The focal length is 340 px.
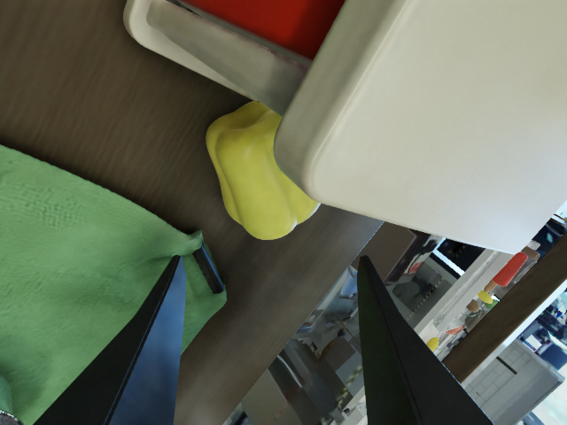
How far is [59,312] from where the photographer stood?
0.558 feet

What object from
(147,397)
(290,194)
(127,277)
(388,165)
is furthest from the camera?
(127,277)

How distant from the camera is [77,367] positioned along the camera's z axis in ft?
0.66

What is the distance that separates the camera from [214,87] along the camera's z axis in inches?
5.86

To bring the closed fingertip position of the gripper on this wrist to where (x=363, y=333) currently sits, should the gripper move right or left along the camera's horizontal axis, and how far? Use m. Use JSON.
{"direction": "right", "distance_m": 0.034}

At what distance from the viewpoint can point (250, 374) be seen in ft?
1.13

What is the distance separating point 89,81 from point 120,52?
1.5 centimetres

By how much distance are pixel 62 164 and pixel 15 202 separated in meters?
0.02

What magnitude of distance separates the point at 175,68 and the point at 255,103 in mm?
36

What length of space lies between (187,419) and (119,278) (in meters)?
0.22

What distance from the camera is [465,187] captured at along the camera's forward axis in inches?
2.98

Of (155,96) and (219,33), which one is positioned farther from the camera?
(155,96)

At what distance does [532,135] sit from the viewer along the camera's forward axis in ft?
0.26

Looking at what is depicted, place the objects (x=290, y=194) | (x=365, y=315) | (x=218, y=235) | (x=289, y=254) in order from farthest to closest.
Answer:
(x=289, y=254) → (x=218, y=235) → (x=290, y=194) → (x=365, y=315)

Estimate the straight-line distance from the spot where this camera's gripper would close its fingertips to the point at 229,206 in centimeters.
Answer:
5.1

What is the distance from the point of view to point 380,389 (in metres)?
0.10

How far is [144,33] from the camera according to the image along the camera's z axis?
114 millimetres

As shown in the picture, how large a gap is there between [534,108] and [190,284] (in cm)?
18.3

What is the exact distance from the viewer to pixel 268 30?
0.208 ft

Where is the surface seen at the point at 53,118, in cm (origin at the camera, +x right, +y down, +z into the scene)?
(-8.3, -3.4, 12.2)

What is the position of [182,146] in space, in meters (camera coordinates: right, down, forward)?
(-0.047, -0.031, 0.157)

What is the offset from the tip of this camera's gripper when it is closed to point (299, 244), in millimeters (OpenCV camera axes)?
(16, 4, 127)

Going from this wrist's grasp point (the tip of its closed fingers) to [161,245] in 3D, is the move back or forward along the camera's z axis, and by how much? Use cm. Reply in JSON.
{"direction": "forward", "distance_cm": 4.3}

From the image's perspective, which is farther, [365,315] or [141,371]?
[365,315]

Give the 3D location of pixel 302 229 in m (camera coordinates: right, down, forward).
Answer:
(0.014, 0.013, 0.248)

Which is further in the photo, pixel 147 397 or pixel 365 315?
pixel 365 315

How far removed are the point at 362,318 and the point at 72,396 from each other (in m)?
0.09
